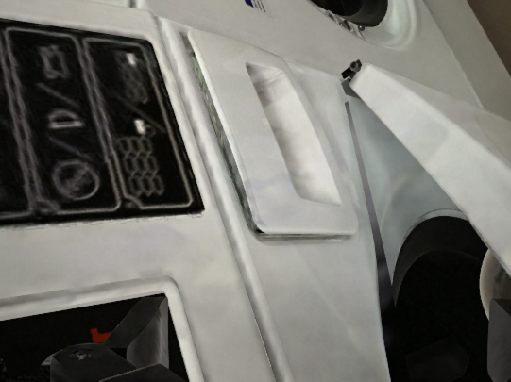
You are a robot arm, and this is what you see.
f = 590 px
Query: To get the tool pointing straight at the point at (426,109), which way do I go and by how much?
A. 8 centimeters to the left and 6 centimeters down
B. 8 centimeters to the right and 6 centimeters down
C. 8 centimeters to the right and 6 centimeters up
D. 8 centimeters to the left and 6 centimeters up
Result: C
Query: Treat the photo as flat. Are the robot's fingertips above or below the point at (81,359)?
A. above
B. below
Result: A
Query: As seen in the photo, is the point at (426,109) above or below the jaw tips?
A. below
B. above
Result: B
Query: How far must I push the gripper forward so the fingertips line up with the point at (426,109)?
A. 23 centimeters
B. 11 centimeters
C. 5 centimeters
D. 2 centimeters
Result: A
